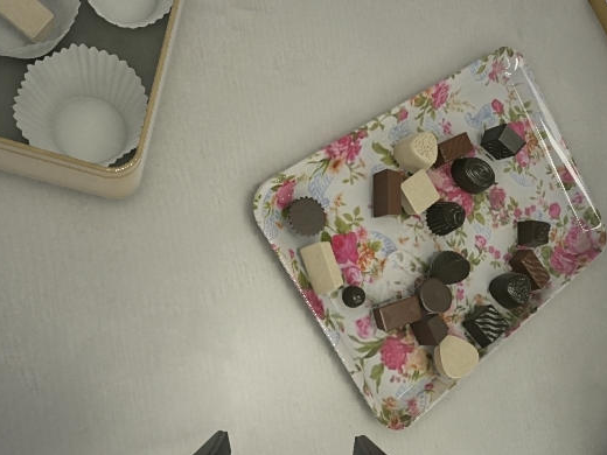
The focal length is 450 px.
The width across the cream bar chocolate near <328, 281> works out to 22 mm.
Edge to edge, the dark brown chocolate near <425, 329> spans 26 mm.
The distance between the lens and the dark brown chocolate near <425, 329> is 343 mm.
Based on the photo, the length of the cream bar chocolate near <328, 281> is estimated at 35 mm.
